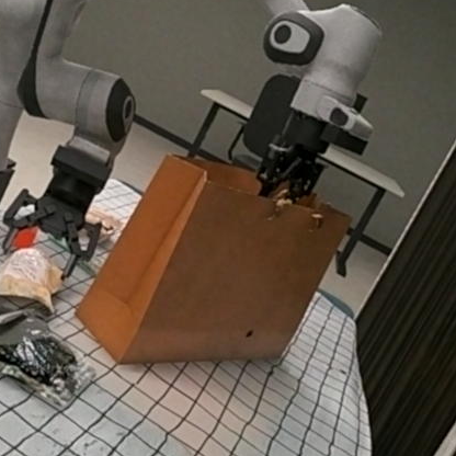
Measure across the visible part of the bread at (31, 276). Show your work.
Actual size ≈ 9.1 cm
Edge pixels: (1, 266), (60, 286)
Size in the image = √((60 - 1)² + (286 - 266)²) = 62 px
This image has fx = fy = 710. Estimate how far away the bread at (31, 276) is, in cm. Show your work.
Depth = focal length · actual size / size in the image = 710 · 9.1 / 62 = 104.2 cm
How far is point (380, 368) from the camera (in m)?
2.015
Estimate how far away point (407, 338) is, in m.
1.966
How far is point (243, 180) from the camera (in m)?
1.151
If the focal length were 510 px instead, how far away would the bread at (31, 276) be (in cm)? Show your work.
Depth = focal length · actual size / size in the image = 510 · 9.1 / 62 = 74.9 cm
